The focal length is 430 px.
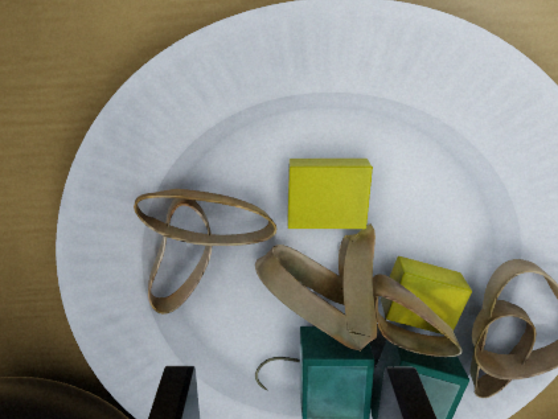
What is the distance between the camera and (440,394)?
183 mm

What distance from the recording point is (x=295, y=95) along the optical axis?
0.16 m

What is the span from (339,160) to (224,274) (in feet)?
0.25

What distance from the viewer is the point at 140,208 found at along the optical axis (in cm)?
17.2

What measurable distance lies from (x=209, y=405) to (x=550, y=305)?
16.1cm

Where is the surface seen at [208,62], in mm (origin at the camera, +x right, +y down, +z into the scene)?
(-24, -49, 144)

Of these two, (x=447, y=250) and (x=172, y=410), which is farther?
(x=447, y=250)

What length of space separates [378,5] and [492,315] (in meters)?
0.14

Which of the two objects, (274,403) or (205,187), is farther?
(274,403)

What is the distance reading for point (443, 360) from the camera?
190 mm

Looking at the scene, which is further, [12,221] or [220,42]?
[12,221]

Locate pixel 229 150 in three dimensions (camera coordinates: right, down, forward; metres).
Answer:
(-0.020, -0.024, 0.178)

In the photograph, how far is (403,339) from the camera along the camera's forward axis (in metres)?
0.18

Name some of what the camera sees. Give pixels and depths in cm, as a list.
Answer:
- rubber band (552, 358): 18.3 cm
- yellow block (323, 202): 17.2 cm
- teal cube (341, 369): 19.1 cm

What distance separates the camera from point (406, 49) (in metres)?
0.14

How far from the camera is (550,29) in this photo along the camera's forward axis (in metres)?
0.16

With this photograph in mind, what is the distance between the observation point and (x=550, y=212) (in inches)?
6.66

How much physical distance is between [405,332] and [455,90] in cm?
10.2
